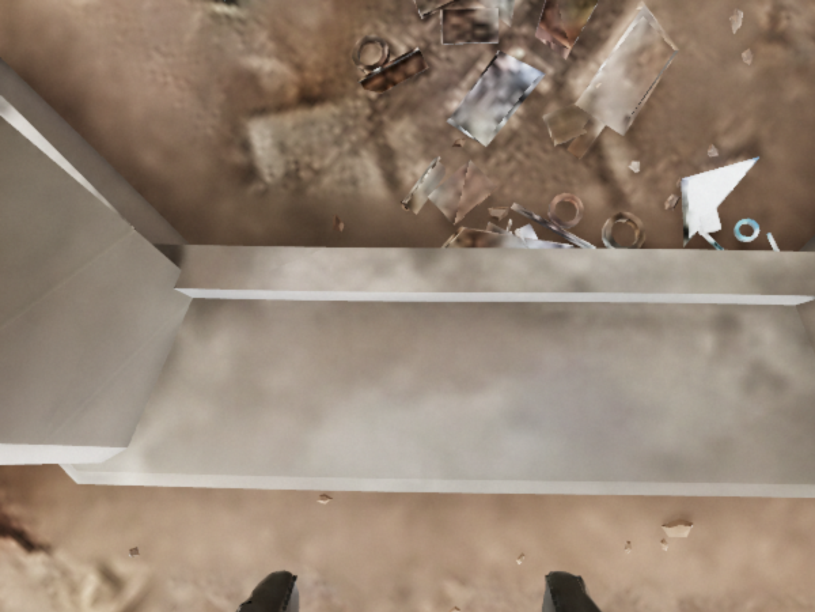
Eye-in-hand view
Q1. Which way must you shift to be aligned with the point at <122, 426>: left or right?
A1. Hmm, left.

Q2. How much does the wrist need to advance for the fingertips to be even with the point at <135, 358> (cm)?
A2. 5 cm more.

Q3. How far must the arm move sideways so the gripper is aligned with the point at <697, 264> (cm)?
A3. From here, 6 cm right.

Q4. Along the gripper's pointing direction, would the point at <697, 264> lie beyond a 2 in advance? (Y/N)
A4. Y

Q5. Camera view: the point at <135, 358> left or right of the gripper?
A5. Looks like left.

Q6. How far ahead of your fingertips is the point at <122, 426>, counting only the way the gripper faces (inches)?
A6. 2 in ahead.

